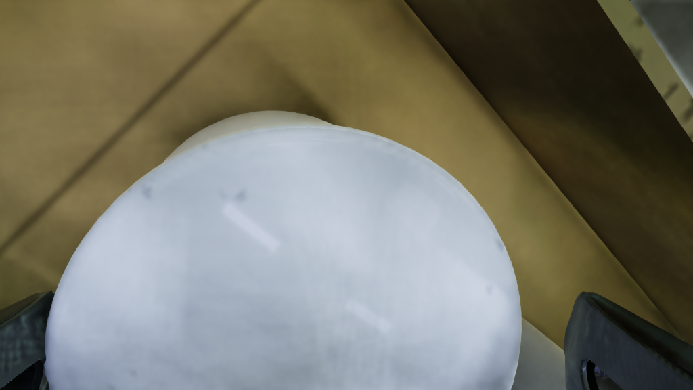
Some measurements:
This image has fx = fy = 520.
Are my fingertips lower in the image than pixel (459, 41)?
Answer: yes
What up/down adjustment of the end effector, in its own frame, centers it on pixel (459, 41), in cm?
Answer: 3.0 cm up
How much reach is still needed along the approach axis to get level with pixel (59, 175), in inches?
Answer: ~2.7 in
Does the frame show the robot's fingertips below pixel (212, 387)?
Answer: no
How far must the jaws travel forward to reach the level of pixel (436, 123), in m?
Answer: ~0.095 m
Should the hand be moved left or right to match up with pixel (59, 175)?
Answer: left
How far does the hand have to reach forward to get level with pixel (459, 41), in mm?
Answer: ~88 mm
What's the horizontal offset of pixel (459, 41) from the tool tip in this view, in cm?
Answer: 4.2 cm right
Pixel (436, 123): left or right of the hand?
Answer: right
